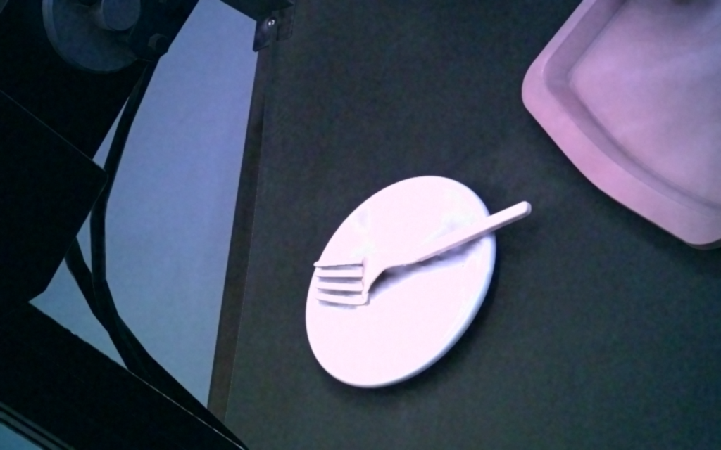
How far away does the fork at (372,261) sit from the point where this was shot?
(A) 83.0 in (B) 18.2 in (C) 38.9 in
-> C
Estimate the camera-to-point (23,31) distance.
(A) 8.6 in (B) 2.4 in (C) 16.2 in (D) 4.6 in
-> C
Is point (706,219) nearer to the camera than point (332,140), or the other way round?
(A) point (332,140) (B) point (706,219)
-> B
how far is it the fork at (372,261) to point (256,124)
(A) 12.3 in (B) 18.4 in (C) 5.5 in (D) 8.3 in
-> C
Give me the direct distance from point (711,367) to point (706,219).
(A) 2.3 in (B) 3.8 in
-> A
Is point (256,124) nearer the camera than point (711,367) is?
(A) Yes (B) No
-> B
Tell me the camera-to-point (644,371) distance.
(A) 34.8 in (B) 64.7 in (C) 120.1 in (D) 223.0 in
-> A
